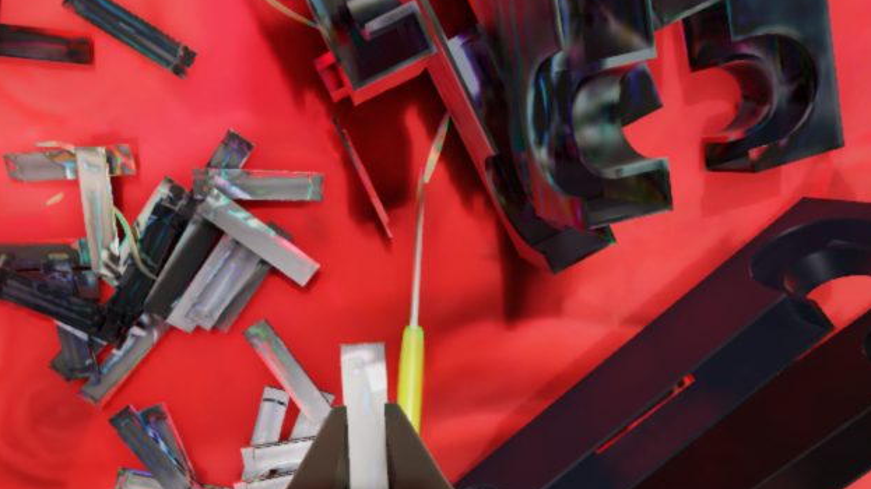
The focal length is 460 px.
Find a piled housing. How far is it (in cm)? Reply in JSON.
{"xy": [569, 20], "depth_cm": 12.6}
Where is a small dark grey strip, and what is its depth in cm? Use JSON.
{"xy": [87, 362], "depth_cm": 16.3}
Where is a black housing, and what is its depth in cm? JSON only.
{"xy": [534, 474], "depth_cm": 15.7}
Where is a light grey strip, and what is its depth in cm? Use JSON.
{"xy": [271, 451], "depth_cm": 17.2}
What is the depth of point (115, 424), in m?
0.169
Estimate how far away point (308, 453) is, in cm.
8.1
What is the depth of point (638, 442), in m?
0.162
